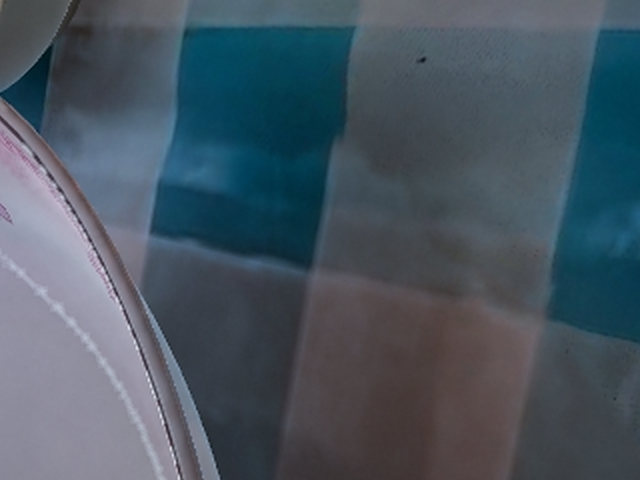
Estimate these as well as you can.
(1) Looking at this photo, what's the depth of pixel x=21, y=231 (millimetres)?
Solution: 153 millimetres.
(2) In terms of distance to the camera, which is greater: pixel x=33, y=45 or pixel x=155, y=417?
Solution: Pixel x=33, y=45.
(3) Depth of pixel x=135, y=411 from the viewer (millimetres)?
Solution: 143 millimetres.
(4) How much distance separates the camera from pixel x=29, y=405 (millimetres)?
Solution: 165 millimetres.
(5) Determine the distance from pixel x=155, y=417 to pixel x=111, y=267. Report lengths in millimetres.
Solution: 42 millimetres.
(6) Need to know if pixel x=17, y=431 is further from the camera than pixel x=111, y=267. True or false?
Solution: True.
